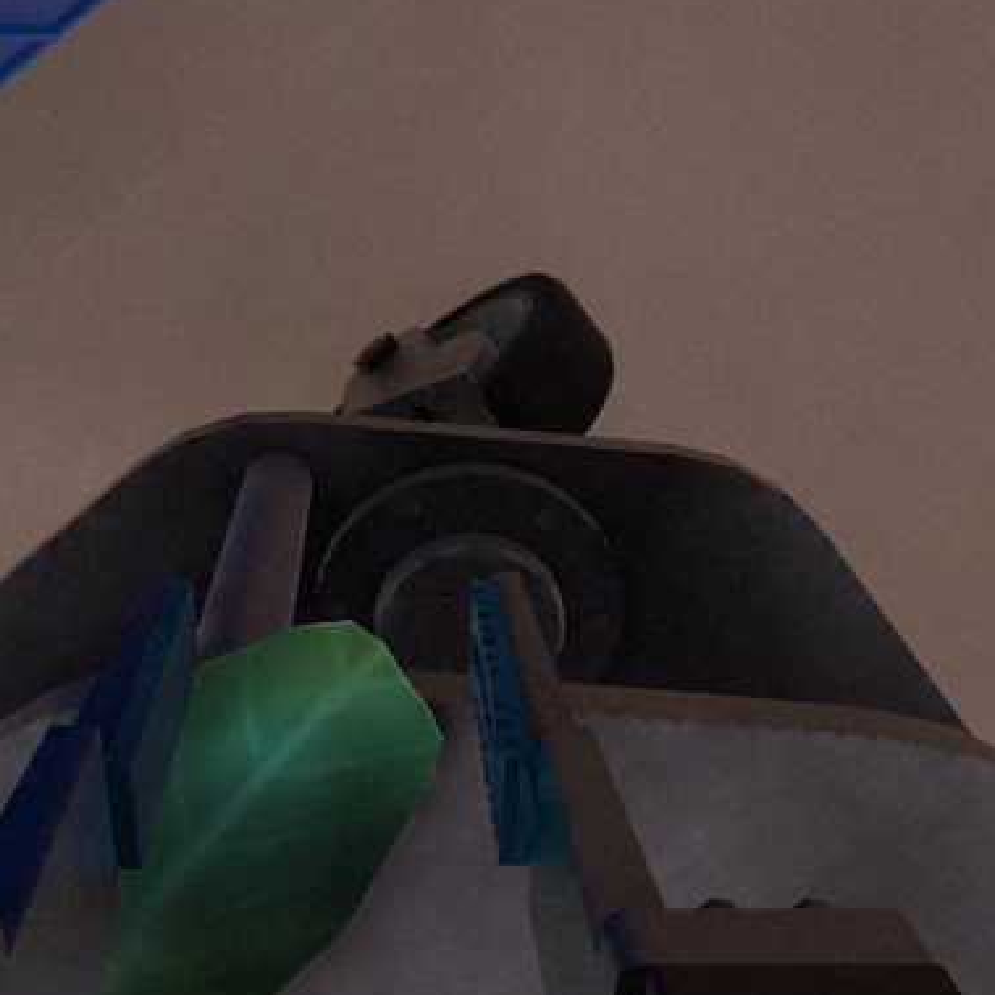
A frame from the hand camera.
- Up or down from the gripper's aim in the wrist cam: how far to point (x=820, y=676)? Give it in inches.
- Should be 3.9 in down.
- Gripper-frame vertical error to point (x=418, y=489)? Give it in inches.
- It's 1.3 in down.
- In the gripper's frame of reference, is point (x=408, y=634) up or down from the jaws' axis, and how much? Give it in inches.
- It's 2.9 in down in the gripper's frame.
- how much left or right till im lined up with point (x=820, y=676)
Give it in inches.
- About 5.8 in right.
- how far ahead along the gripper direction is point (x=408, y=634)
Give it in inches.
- 5.0 in.
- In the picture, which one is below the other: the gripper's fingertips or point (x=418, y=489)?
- In the picture, the gripper's fingertips are below point (x=418, y=489).
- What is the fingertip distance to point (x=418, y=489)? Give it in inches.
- My estimate: 5.6 in.
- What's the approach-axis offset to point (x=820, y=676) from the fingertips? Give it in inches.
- 5.8 in more.
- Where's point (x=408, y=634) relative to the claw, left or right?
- I'd say right.
